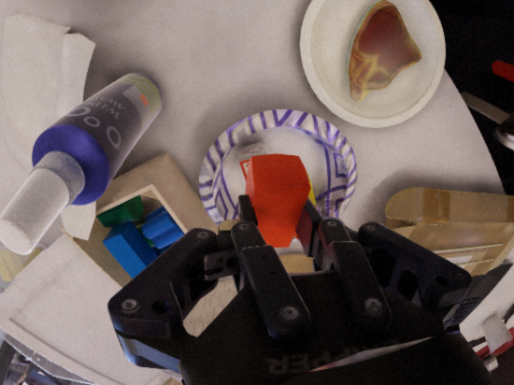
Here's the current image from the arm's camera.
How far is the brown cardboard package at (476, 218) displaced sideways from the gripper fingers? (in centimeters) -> 29.8 centimeters to the right
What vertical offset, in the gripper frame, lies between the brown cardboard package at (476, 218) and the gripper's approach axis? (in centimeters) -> 6.2 centimeters down
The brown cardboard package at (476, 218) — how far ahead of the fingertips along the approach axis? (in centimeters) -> 7.4 centimeters
